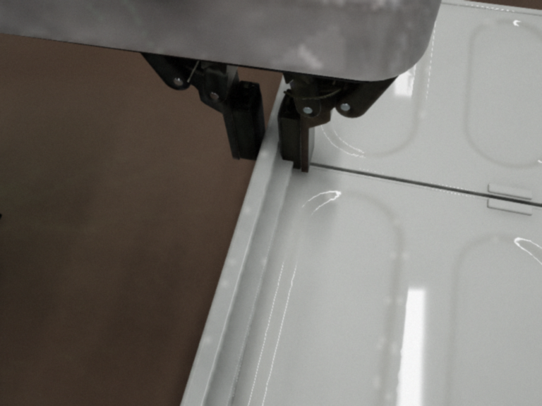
Q: Tell me if the surface at (99,175) is nearer to the camera than 40 inches.
A: Yes
Q: Tell me if the surface at (308,254) is nearer to the camera than 6.9 inches.
A: No
Q: Tell me if the surface at (95,211) is nearer to the camera than 13 inches.
A: No
Q: Tell me if the surface at (123,39) is nearer to the camera than 2 inches.
A: No
Q: Tell me if the surface at (257,167) is nearer to the camera than 20 inches.
A: Yes
Q: Tell me if the surface at (468,84) is nearer to the camera than 8 inches.
A: No
